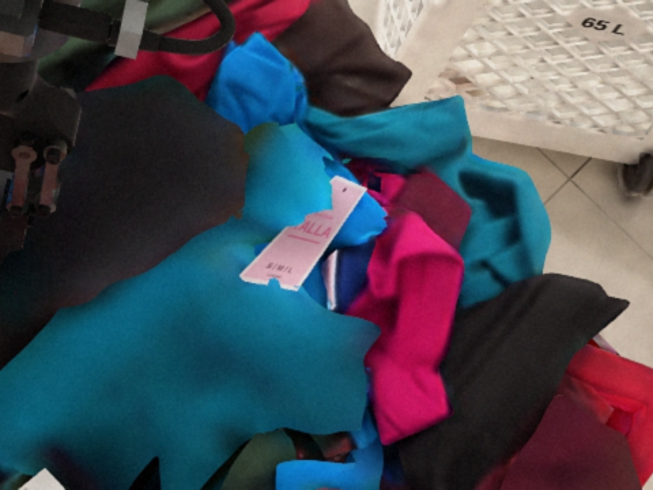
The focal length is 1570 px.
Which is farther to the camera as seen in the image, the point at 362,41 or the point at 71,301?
the point at 362,41

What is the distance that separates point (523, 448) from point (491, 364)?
0.051 m

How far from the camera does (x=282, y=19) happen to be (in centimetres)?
85.9

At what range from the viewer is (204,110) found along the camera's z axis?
0.835m

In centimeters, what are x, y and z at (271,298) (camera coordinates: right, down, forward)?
(-2.8, 2.8, 80.6)

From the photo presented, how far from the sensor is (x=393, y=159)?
85.8cm

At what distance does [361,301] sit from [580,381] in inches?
5.55

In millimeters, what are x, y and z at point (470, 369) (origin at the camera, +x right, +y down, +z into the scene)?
(76, 66, 830)

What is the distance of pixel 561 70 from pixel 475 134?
0.177 m

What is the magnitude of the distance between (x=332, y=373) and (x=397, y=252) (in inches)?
2.82

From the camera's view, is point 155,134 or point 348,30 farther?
point 348,30

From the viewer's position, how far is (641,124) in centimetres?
193.3

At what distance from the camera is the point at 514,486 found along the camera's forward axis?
804 millimetres

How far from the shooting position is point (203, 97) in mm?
850

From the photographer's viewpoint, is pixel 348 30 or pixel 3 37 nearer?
pixel 3 37

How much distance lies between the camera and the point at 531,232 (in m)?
0.873

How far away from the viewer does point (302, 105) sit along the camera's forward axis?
2.837 ft
